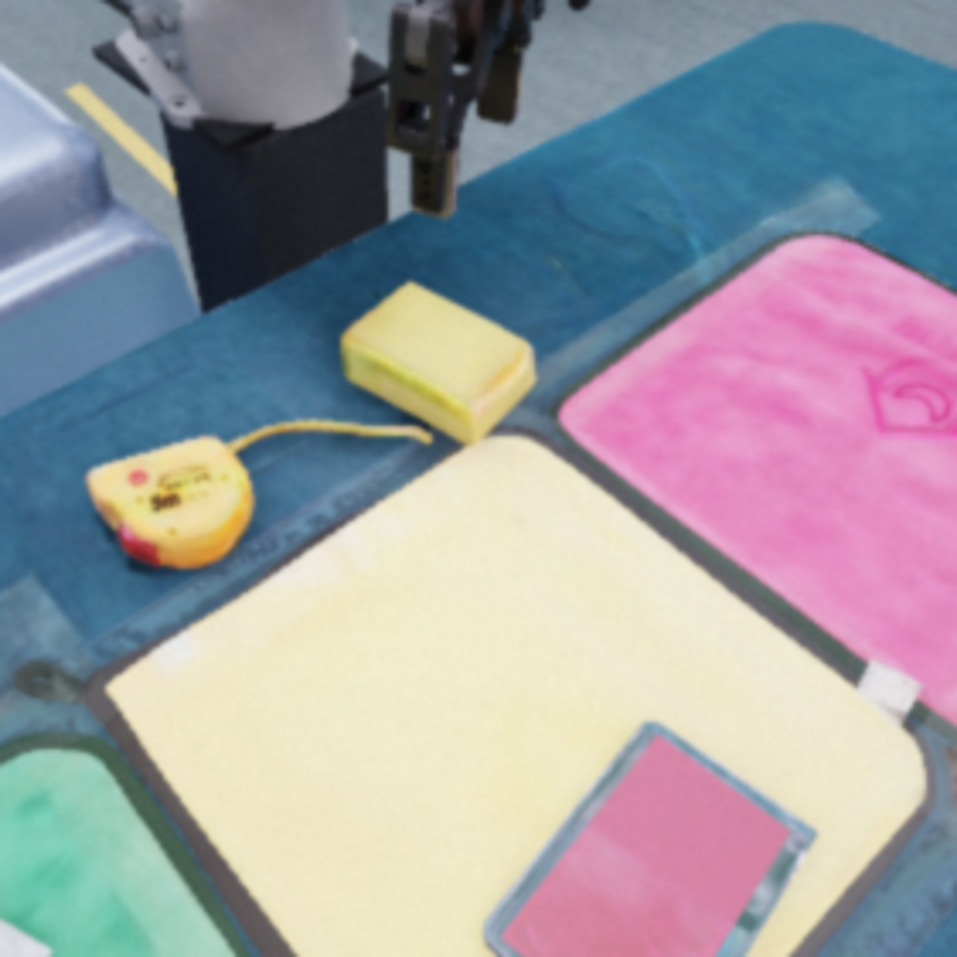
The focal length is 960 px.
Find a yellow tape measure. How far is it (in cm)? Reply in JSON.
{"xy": [192, 529], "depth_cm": 48.9}
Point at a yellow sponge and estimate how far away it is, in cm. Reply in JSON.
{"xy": [420, 335], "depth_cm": 56.7}
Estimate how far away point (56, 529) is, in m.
0.52
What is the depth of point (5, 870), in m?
0.41
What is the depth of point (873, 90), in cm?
80.3
